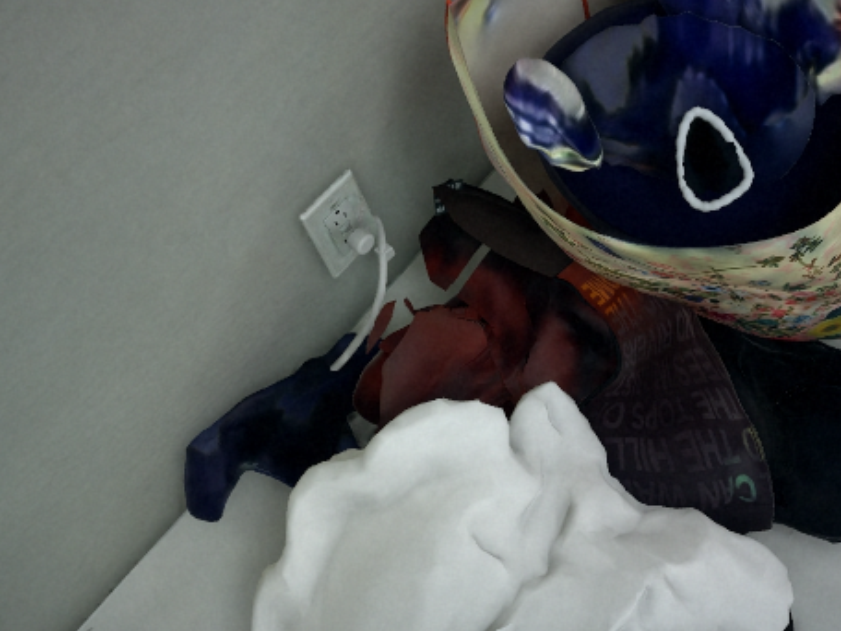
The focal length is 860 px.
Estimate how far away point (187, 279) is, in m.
0.730
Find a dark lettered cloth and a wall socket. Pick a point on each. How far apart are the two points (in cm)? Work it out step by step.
Dark lettered cloth: at (655, 412), depth: about 76.5 cm
Wall socket: at (323, 231), depth: about 82.5 cm
Offset in the image plane: about 34.6 cm
Depth offset = 82.5 - 76.5 = 6.0 cm
Distance = sqrt(offset in the image plane^2 + depth offset^2) = sqrt(34.6^2 + 6.0^2) = 35.1 cm
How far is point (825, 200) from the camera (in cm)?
65.8
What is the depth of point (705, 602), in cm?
65.1
